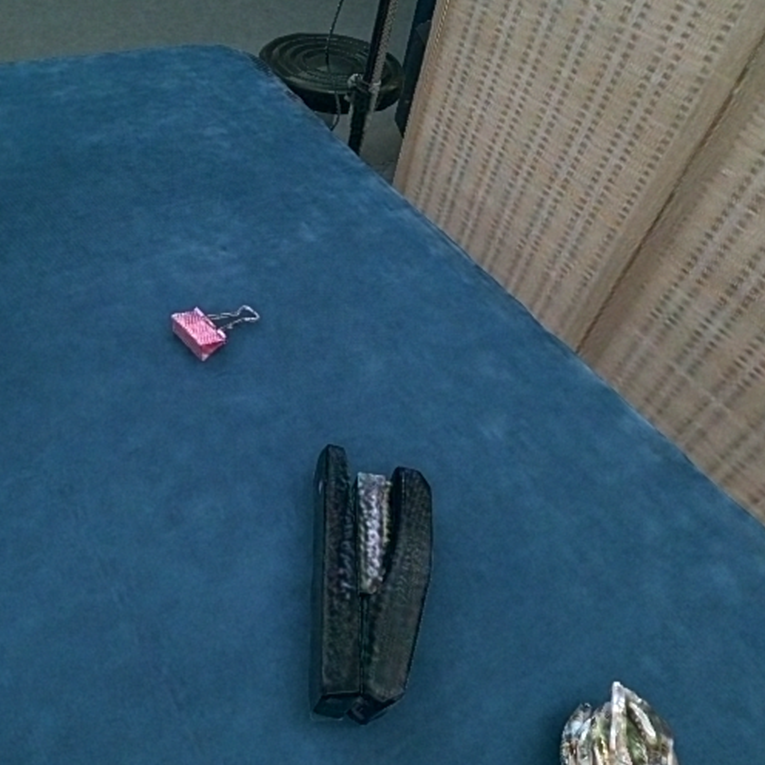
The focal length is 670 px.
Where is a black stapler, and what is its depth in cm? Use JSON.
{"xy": [357, 565], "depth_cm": 30.0}
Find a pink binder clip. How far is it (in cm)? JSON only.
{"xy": [193, 337], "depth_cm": 40.7}
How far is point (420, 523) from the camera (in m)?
0.324
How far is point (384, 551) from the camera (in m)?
0.319
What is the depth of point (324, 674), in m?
0.265
